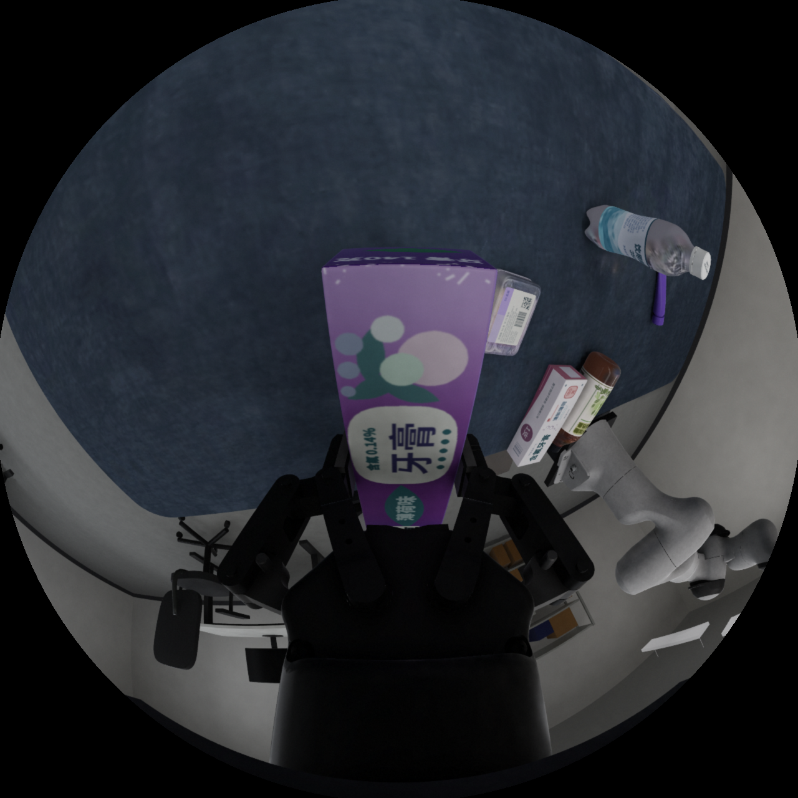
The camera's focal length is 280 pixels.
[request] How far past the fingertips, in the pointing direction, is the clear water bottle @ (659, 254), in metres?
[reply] The clear water bottle @ (659, 254) is 0.084 m ahead.
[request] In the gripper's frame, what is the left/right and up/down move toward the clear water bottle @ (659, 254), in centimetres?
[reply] Aligning the claw with the clear water bottle @ (659, 254) in the gripper's own frame takes 25.6 cm right and 14.6 cm up.
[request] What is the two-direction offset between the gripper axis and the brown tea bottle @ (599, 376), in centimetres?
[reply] The sideways and vertical offset from the gripper's axis to the brown tea bottle @ (599, 376) is 31.0 cm right and 4.4 cm down.
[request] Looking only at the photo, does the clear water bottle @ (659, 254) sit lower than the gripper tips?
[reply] No.
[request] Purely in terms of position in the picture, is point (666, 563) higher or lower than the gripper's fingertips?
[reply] In the picture, point (666, 563) appears lower than the gripper's fingertips.
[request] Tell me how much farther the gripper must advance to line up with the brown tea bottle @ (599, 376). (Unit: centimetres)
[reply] Approx. 20.1 cm.
